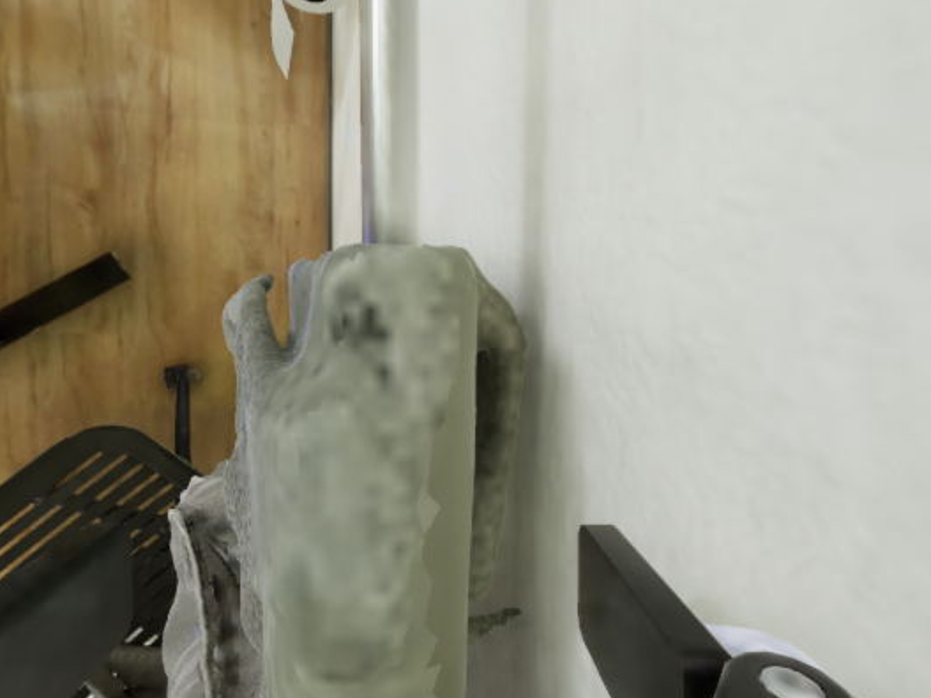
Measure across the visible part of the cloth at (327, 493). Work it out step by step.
True size: about 12.6 cm
Edge pixels: (222, 493), (507, 493)
Size in pixels = 507 - 222 = 285 px
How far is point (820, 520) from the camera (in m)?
0.093
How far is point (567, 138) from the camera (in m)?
0.177
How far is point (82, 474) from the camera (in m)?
0.687
